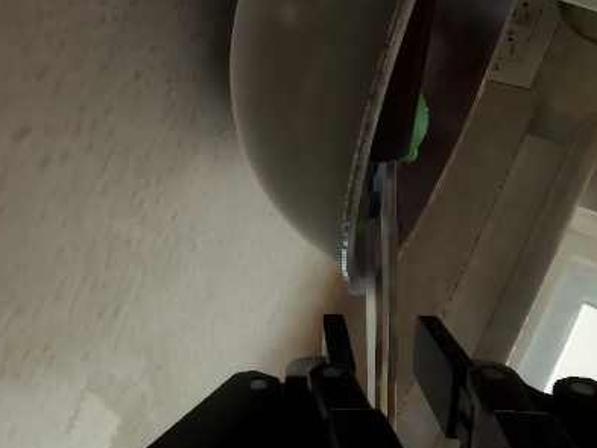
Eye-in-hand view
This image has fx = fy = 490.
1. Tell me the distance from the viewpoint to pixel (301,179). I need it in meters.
0.149 meters
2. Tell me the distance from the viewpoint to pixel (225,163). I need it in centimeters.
21.8 centimeters
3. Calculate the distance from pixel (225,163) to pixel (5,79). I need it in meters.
0.111 meters
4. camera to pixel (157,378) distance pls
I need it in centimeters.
24.0 centimeters
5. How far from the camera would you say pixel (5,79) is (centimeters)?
11.3 centimeters
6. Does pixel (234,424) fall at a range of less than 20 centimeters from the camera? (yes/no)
Yes
